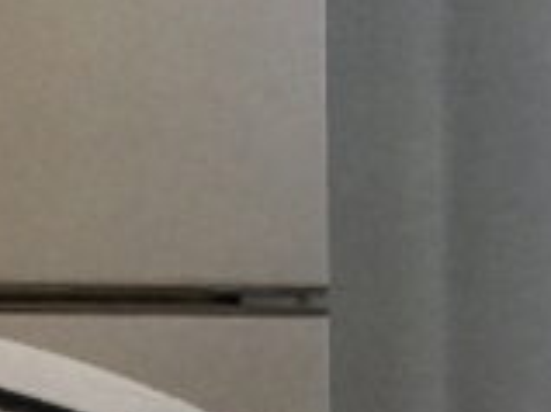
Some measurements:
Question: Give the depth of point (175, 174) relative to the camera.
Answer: It's roughly 1.29 metres from the lens.

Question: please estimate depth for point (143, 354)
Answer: It's 1.26 metres away.

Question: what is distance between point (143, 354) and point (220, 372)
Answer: I'd say 0.06 metres.

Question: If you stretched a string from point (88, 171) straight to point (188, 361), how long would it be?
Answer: I get 0.16 metres.

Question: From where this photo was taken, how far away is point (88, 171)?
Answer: About 1.27 metres from the camera.

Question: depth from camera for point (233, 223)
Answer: About 1.29 metres from the camera.

